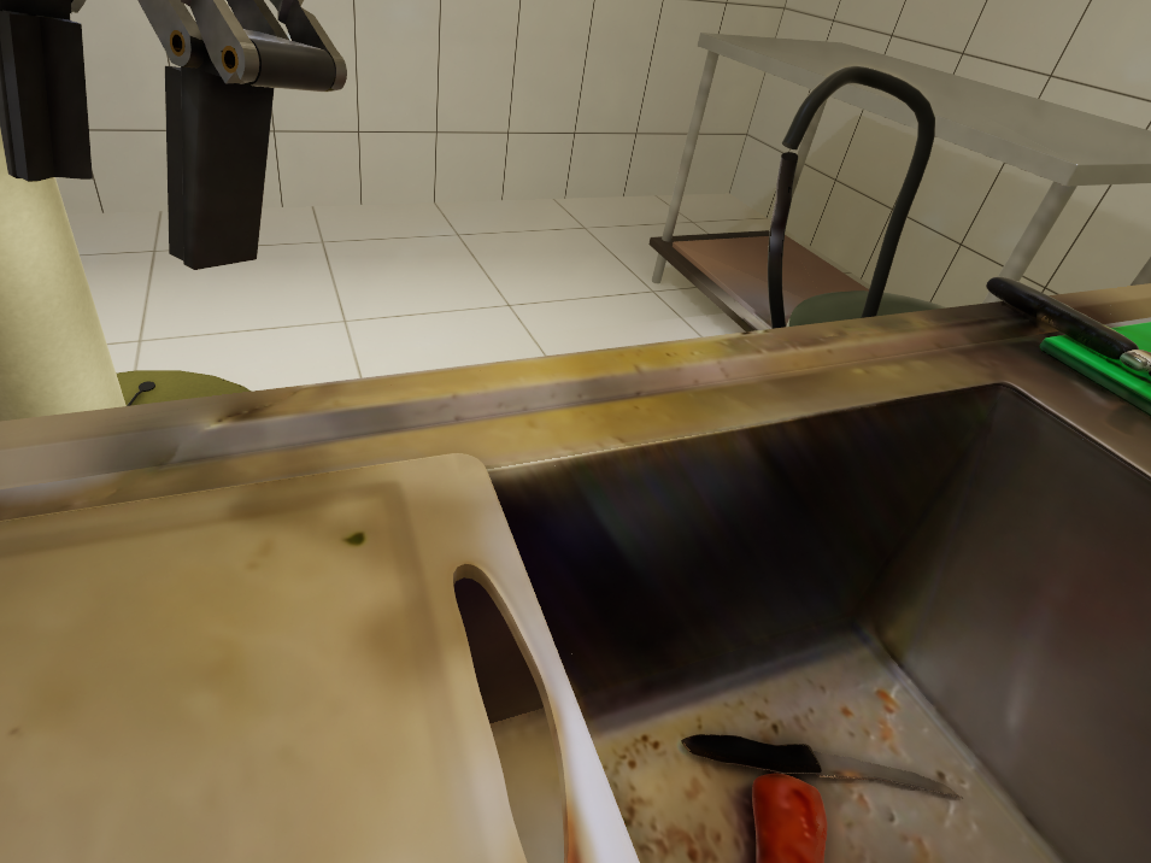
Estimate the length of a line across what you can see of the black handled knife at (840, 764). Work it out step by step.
Actual size ~ 20.9 cm
Edges: (682, 743), (929, 777)
Size in the image = sqrt((929 - 682)**2 + (777 - 743)**2) = 249 px
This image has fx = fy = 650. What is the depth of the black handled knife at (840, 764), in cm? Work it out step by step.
Depth = focal length * actual size / size in the image = 650 * 20.9 / 249 = 54.6 cm
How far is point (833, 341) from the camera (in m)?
0.511
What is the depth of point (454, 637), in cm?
26.7
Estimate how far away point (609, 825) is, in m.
0.218
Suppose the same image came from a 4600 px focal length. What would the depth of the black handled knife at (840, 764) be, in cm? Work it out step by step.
Depth = focal length * actual size / size in the image = 4600 * 20.9 / 249 = 386.1 cm
